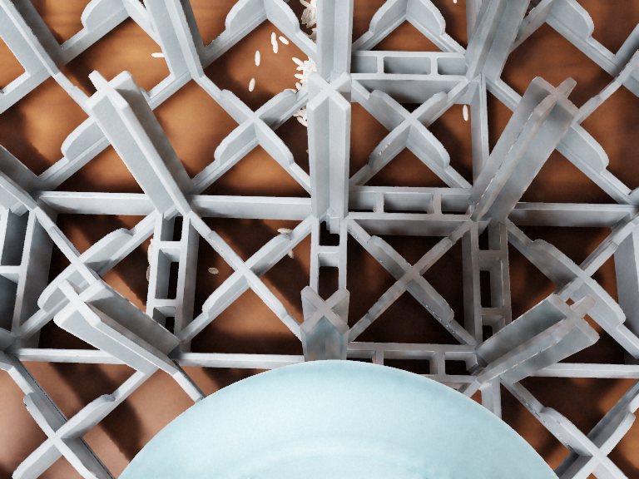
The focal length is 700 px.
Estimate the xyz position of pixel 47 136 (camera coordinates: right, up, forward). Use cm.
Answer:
(-10.4, 3.9, 26.7)

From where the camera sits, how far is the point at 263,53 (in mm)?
276

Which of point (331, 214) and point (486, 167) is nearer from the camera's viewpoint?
point (486, 167)

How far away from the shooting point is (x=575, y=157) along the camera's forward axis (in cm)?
24.3

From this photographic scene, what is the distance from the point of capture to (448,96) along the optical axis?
0.248 m

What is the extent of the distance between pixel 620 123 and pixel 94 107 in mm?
194

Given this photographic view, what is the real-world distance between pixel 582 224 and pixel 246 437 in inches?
8.08

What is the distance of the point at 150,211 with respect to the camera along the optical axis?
0.822ft

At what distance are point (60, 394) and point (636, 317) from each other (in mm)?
193

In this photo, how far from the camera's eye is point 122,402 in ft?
0.777

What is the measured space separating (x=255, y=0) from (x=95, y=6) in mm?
57

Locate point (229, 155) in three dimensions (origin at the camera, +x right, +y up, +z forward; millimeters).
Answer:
(-31, 29, 242)

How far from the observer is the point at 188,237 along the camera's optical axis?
0.769ft

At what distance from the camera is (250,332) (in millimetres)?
243

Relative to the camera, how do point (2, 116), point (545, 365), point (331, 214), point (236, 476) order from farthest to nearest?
point (2, 116)
point (331, 214)
point (545, 365)
point (236, 476)

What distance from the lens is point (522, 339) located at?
0.179 metres

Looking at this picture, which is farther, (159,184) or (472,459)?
(159,184)
